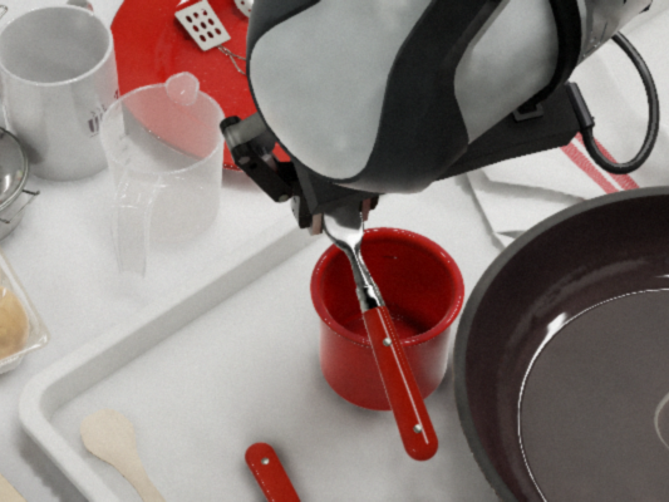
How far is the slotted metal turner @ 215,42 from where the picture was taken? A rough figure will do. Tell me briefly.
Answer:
48 inches.
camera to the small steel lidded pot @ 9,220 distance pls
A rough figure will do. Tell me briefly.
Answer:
Roughly 43 inches.
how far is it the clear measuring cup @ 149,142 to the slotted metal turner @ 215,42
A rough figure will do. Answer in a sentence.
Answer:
I'd say 6 inches.
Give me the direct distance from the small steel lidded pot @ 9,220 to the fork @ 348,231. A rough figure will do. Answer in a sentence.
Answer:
It comes to 12 inches.
